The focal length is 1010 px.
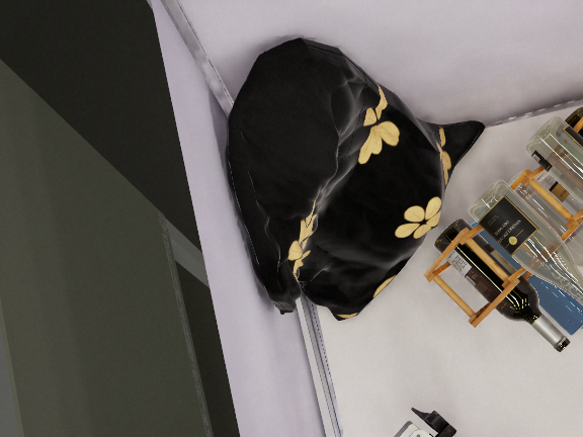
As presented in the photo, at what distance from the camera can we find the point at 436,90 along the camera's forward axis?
1.83 meters

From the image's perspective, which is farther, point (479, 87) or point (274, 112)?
point (479, 87)

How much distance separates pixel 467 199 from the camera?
78.54 inches

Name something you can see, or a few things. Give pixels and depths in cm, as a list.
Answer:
- clear glass bottle [573,154]: 171.8 cm
- dark wine bottle [518,299]: 175.3 cm
- wooden wine rack [468,235]: 173.8 cm

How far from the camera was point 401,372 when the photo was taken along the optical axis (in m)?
1.93

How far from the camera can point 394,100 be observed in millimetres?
1725

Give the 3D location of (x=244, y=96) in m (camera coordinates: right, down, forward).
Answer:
(-0.065, -0.170, 1.409)

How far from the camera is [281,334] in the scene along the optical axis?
164.3 cm

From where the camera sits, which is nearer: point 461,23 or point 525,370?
point 461,23

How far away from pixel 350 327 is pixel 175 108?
927 mm

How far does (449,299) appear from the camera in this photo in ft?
6.41

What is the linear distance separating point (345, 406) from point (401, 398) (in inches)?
4.22

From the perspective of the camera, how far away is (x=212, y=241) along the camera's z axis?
3.803ft

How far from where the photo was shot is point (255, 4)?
53.07 inches

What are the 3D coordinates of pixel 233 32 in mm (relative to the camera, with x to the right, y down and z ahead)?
(-81, -259, 1412)

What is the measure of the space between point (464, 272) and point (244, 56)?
58.9 centimetres

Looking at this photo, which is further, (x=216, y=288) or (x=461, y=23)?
(x=461, y=23)

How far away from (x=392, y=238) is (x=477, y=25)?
403 millimetres
